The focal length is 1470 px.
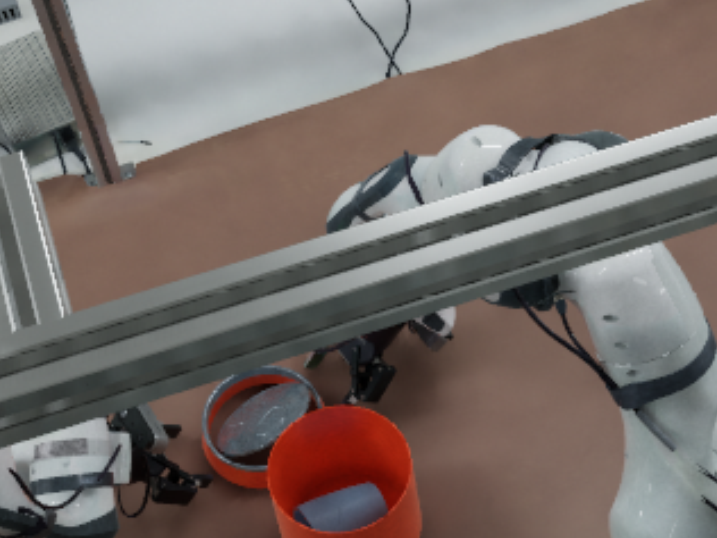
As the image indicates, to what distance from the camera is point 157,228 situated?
2.269 m

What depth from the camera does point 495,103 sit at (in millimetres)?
2355

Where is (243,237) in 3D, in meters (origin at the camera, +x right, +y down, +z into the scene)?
(-0.175, -0.048, 2.242)

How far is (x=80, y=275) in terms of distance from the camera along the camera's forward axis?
7.309 ft

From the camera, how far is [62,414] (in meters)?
0.721

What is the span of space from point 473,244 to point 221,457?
1.283 meters

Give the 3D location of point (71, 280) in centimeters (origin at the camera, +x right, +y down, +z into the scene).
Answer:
(-43.7, 1.7, 222.4)

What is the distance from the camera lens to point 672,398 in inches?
55.79

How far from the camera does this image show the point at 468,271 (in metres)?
0.731

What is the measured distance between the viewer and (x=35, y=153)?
2363mm

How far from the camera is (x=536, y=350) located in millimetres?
2069

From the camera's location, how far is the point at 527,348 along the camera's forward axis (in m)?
2.072

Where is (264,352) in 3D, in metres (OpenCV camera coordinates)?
(-0.047, 0.042, 0.732)

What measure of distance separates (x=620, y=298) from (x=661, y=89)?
40.49 inches

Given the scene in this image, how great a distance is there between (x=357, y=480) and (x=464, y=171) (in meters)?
0.607

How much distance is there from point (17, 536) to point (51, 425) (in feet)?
2.948
